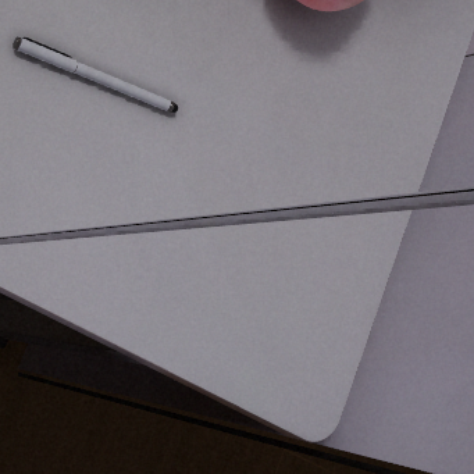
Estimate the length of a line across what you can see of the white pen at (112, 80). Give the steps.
Real size ≈ 13.8 cm
Edges: (14, 40), (177, 108)
Apparent size = √((177 − 14)² + (108 − 40)²) = 177 px
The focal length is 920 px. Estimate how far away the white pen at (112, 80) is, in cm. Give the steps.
Depth = focal length × real size ÷ apparent size = 920 × 13.8 ÷ 177 = 71.7 cm
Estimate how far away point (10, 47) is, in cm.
65.3
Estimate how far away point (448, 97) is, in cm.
87.2
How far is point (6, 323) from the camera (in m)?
1.309
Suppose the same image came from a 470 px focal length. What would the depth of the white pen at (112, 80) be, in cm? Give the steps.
Depth = focal length × real size ÷ apparent size = 470 × 13.8 ÷ 177 = 36.6 cm
